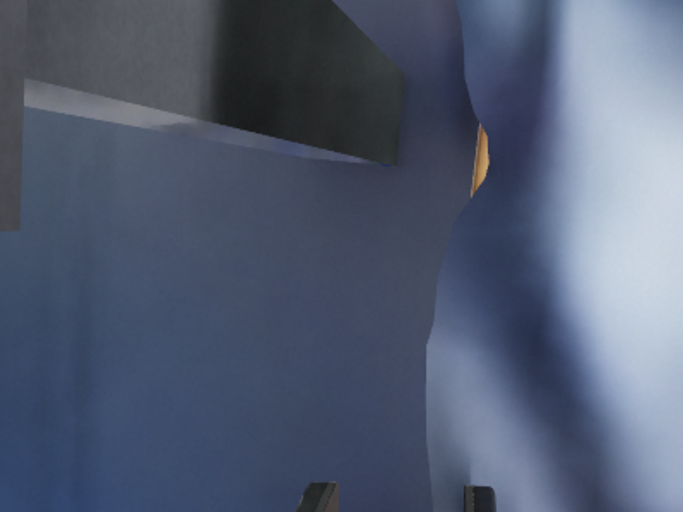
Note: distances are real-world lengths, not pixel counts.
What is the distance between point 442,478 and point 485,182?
0.074 m

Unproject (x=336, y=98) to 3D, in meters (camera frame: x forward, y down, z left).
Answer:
(0.645, -0.150, 0.001)

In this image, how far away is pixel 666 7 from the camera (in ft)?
0.453

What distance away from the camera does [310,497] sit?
0.489 feet

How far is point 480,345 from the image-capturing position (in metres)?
0.158

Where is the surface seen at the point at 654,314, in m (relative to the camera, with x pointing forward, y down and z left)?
(0.143, 0.013, -0.071)

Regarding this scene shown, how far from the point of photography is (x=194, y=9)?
37.7cm

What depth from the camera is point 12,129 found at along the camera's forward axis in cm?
19.0

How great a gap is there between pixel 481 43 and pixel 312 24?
43.3 centimetres

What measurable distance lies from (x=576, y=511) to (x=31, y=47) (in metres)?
0.248

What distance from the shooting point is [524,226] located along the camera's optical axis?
0.494ft

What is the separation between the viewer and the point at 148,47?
34.0 cm

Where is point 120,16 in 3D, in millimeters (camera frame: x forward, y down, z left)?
(317, -108, 97)

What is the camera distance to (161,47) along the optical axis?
1.154 feet

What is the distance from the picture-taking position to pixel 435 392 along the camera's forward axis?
162mm
